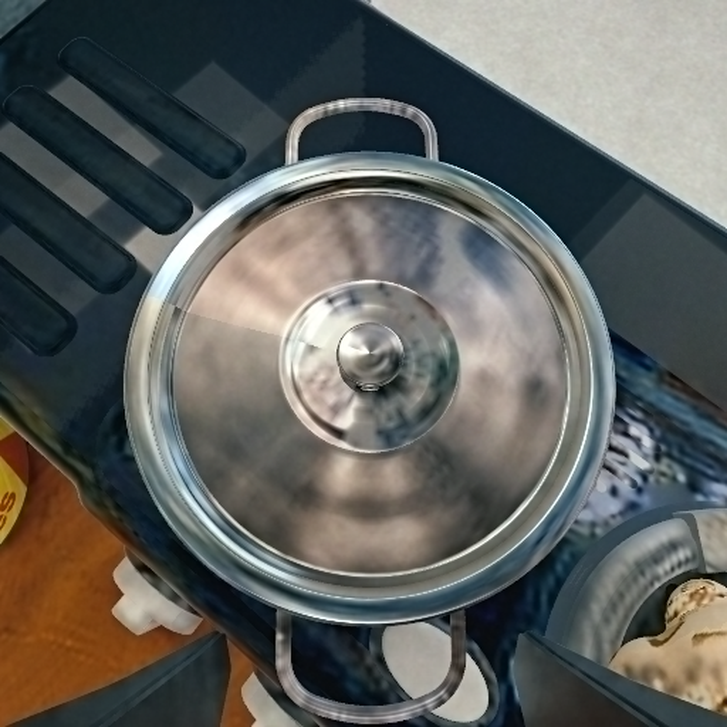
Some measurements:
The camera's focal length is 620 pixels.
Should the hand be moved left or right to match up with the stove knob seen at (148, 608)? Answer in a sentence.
Relative to my fingers, the stove knob seen at (148, 608) is on my left.
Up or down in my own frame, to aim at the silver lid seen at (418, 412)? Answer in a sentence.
Going by the hand-eye camera, the hand must shift toward the silver lid seen at (418, 412) up.
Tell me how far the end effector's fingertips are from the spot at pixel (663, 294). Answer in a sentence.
From the fingertips, the distance to the spot at pixel (663, 294) comes to 123 mm.
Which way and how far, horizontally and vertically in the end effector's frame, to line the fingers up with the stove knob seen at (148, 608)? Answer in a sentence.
To center the stove knob seen at (148, 608) on the tool axis, the gripper moves 58 mm left and 26 mm down.
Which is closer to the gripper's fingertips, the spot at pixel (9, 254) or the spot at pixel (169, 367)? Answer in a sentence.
Between the spot at pixel (9, 254) and the spot at pixel (169, 367), the closer to the fingers is the spot at pixel (169, 367).
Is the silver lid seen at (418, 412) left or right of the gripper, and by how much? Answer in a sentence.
Seen from the wrist camera, the silver lid seen at (418, 412) is offset from the fingertips by 9 mm right.
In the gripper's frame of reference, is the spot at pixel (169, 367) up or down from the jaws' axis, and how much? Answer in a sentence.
The gripper's vertical error to the spot at pixel (169, 367), expressed in its own frame, is 45 mm up.
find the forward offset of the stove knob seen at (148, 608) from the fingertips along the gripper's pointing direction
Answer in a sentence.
The approach depth from the fingertips to the stove knob seen at (148, 608) is about 31 mm.
